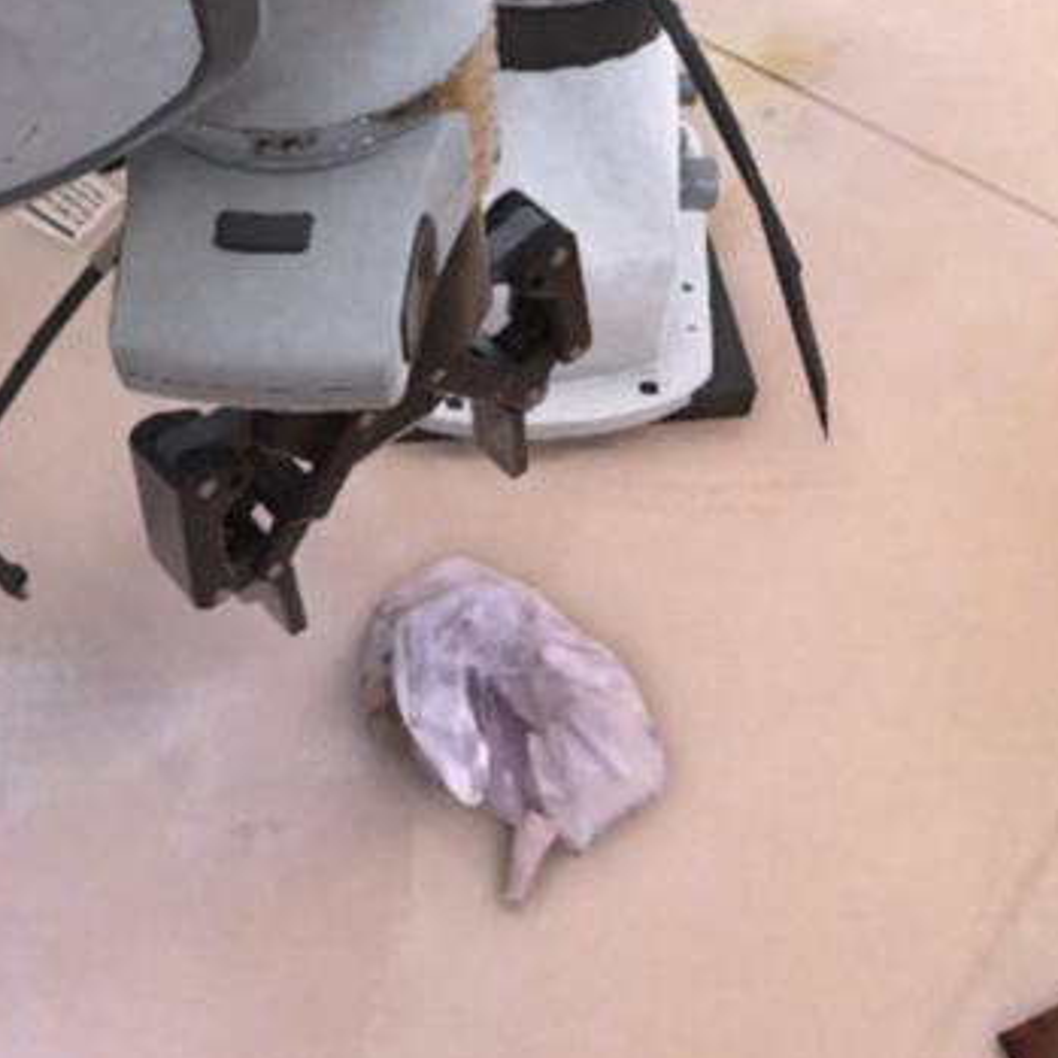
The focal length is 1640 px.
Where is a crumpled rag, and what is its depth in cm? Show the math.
Pixel: (580, 716)
Edge pixels: (404, 582), (606, 832)
Size in pixels = √((606 − 404)² + (832 − 582)²) = 321 px
True size ≈ 11.6 cm
Distance = focal length × true size ÷ size in pixels = 1640 × 11.6 ÷ 321 = 59.3 cm
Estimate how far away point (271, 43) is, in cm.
33.2
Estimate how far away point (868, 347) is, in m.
0.71
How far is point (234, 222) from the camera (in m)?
0.35
